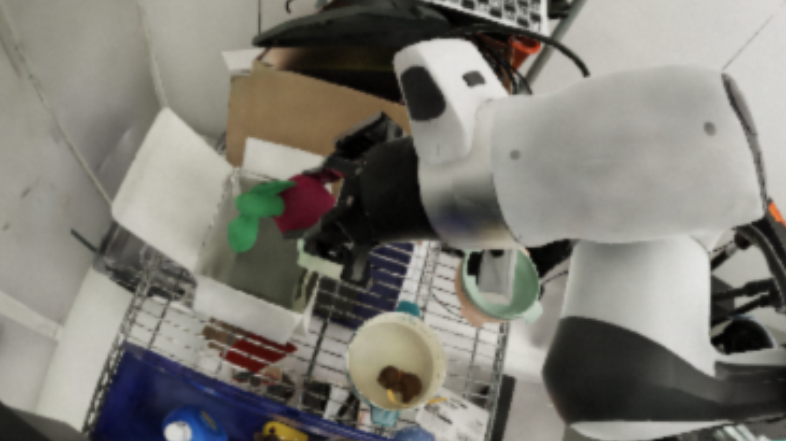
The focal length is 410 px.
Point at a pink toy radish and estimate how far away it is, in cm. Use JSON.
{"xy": [263, 198], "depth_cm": 33.6}
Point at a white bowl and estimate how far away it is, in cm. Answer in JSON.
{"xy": [397, 332], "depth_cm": 55.0}
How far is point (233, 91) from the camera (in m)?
0.461
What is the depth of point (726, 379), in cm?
15.0
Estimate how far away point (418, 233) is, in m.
0.256
